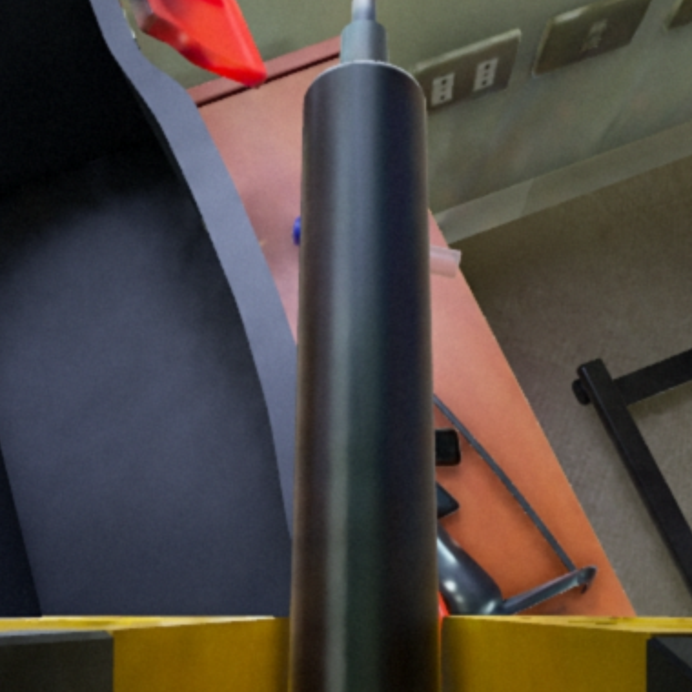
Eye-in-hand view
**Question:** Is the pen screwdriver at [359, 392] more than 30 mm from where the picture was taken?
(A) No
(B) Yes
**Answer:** B

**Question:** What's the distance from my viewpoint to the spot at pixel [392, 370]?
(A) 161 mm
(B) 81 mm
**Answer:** B

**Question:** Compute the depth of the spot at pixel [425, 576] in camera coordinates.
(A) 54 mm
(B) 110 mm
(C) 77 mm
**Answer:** C

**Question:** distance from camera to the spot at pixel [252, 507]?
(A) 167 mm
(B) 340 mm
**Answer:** B

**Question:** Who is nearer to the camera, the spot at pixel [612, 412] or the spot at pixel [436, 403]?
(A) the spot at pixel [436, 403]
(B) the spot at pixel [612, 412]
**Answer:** A

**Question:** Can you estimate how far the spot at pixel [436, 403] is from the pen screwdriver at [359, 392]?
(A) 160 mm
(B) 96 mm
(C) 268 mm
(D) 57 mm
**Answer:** C

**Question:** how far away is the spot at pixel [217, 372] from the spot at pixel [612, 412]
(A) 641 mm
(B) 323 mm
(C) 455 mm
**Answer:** A

